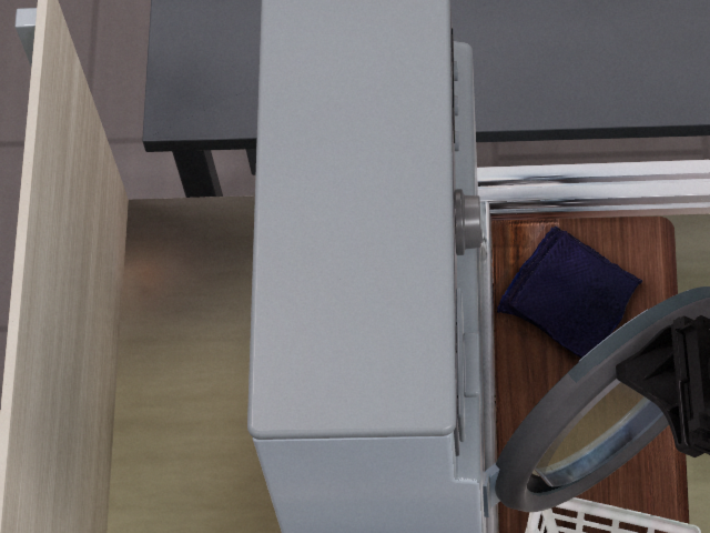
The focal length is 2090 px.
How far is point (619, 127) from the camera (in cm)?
221.5
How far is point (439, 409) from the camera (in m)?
1.43
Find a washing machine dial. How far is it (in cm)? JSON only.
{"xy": [470, 219], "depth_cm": 153.0}
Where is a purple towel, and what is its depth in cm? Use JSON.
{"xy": [556, 287], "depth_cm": 198.3}
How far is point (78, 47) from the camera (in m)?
3.19
